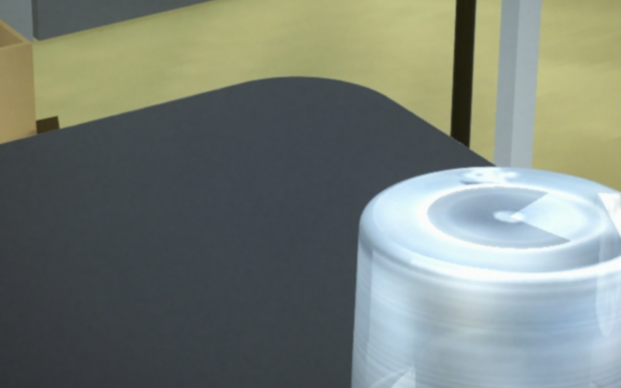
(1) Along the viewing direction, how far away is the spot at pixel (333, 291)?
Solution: 940 millimeters
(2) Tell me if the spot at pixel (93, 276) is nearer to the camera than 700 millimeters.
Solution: no
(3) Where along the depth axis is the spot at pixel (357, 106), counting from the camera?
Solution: 1096 millimeters
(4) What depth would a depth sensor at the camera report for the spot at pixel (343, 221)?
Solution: 994 millimeters
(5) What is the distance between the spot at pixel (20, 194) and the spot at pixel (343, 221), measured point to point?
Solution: 141 millimeters
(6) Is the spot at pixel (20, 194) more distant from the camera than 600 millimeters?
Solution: yes
